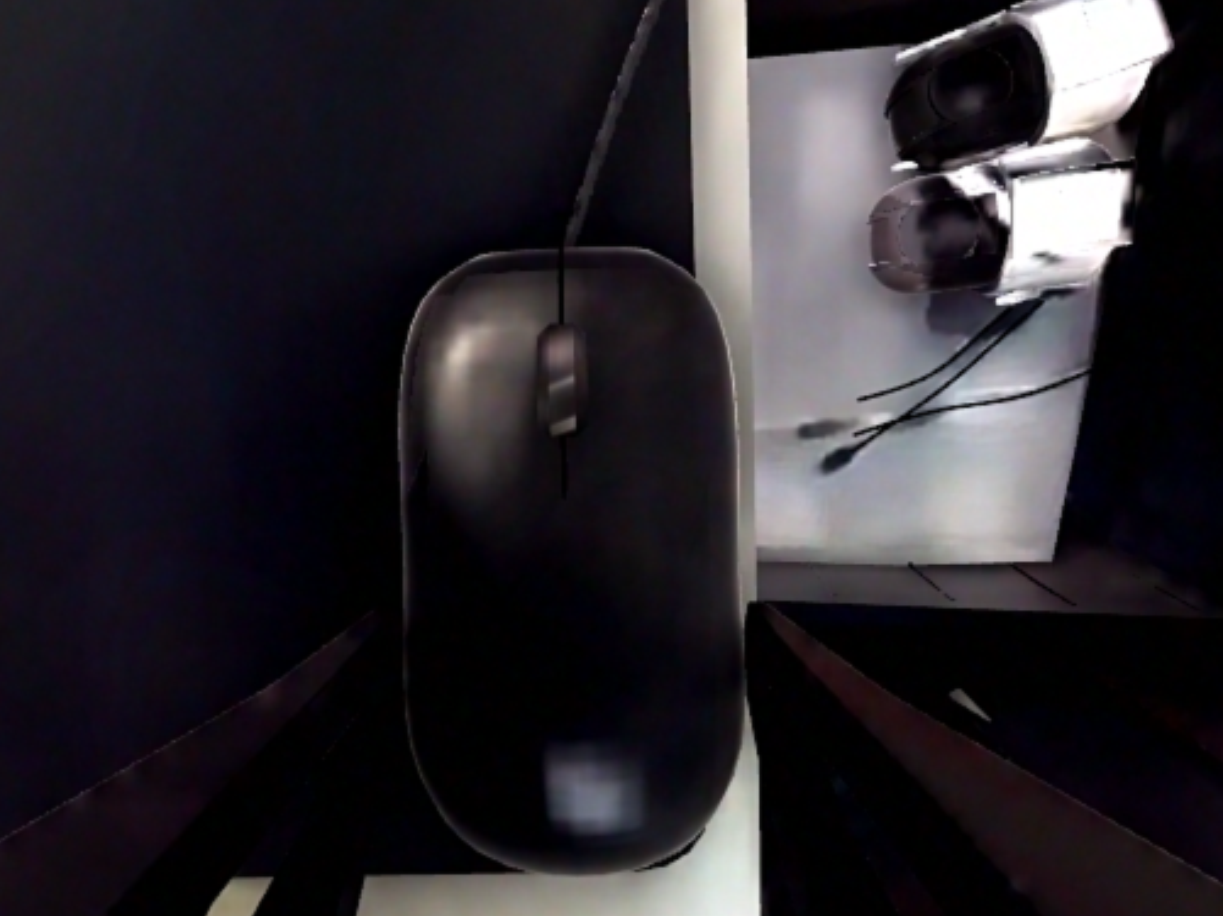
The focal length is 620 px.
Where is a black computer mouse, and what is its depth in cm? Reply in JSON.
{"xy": [633, 616], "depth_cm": 8.4}
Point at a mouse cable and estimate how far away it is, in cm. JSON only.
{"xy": [589, 174], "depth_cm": 10.3}
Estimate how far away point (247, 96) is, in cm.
11.1
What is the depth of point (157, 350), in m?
0.12
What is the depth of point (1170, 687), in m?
0.57
